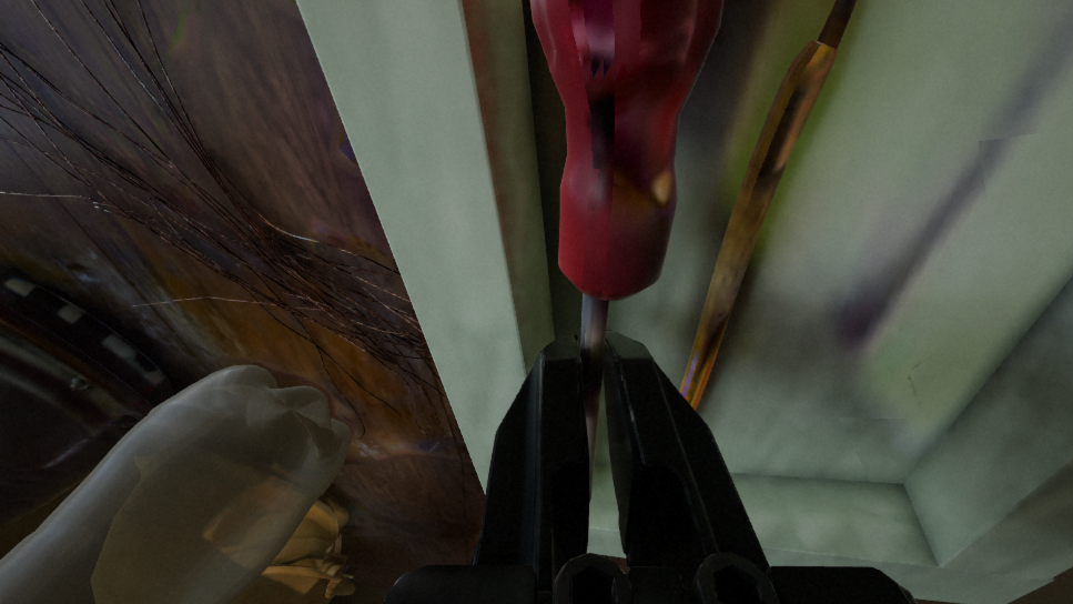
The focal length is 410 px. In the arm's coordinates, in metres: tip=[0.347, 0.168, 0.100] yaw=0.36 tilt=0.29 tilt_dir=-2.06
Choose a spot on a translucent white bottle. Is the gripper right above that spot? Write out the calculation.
Translucent white bottle: pixel (125, 522)
Spot straight below the gripper: (600, 286)
Offset right in the image ≈ -0.221 m
Offset up in the image ≈ -0.135 m
Image right, in the arm's axes = (cos(yaw), sin(yaw)) = (cos(0.36), sin(0.36)) = (0.936, 0.352)
Image up, in the arm's axes = (-sin(yaw), cos(yaw)) = (-0.352, 0.936)
Move = offset right × image right + offset up × image up = -0.221 × (0.936, 0.352) + (-0.135) × (-0.352, 0.936) = (-0.159, -0.204) m
New position = tip + move = (0.347, 0.168) + (-0.159, -0.204) = (0.188, -0.036) m
Length of the move = √((-0.159)² + (-0.204)²) = 0.259 m
Lined up (within 0.02 m)? 0.259 ≥ 0.02, so no
